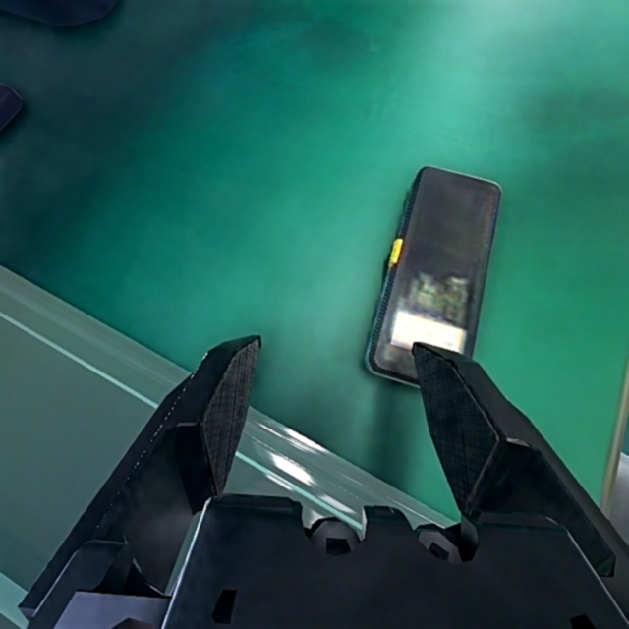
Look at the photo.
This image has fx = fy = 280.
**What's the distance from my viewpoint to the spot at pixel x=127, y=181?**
0.168 m

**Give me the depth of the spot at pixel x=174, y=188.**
0.167 m

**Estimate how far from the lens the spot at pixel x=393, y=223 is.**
0.160 m

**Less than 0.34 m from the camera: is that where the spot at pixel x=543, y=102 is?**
yes

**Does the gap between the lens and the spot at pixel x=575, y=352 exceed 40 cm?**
no

